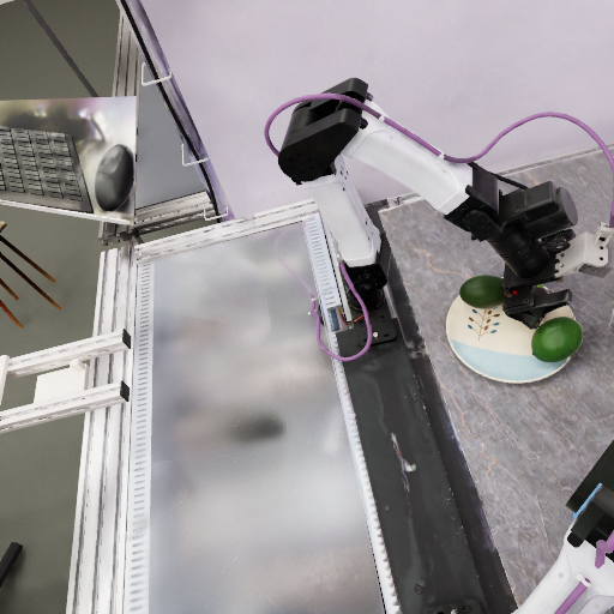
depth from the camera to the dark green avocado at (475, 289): 92 cm
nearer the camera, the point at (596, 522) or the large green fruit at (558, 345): The point at (596, 522)
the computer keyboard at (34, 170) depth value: 83 cm
